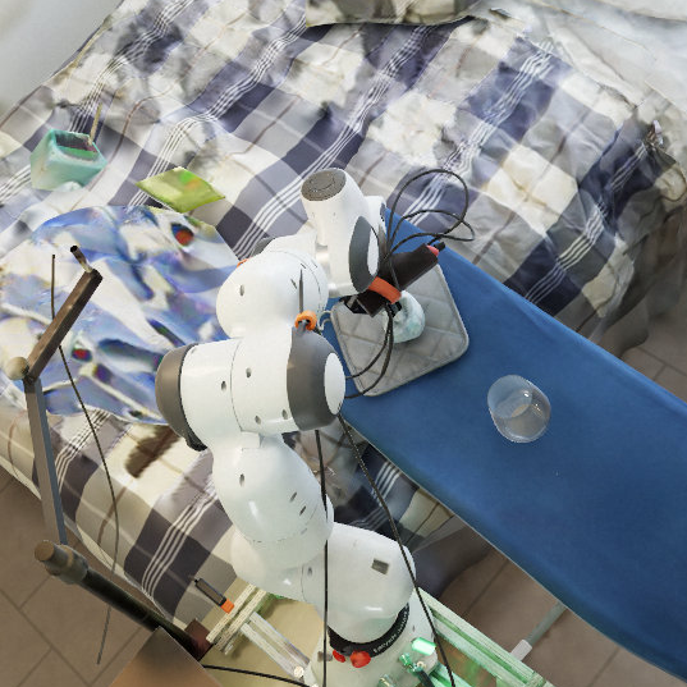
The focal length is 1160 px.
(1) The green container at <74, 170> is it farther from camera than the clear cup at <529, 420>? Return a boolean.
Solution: true
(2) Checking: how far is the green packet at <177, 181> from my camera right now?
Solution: 2.45 meters
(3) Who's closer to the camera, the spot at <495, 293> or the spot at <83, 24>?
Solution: the spot at <495, 293>
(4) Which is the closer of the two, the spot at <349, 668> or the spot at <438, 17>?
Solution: the spot at <349, 668>
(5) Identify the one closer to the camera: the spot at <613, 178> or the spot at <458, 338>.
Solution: the spot at <458, 338>
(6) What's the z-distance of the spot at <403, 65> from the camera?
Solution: 2.54 meters
